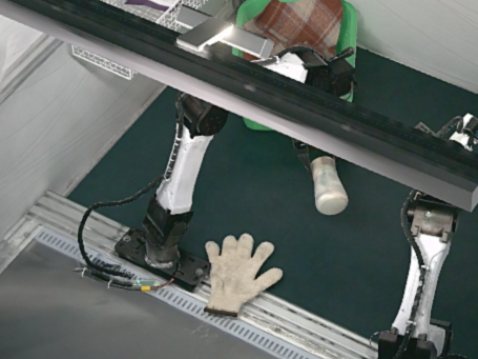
Input: Teleop here, how wide is the white jar located at 331,185 so I can set the jaws in feet? Reply in plain English.
Output: Maybe 0.2 feet.
Input: Give me the longest visible dimension of the white jar located at 331,185. In feet, please. Reply in plain English.
Output: close to 0.3 feet
Input: what depth is the white jar located at 331,185 at
In feet, please. Reply in plain English.
Output: It's 12.2 feet away.
Input: Tell me how far into the scene the cream work glove sits, measured from the camera. In feet, please. Reply in plain English.
Output: The camera is 12.3 feet from the cream work glove.
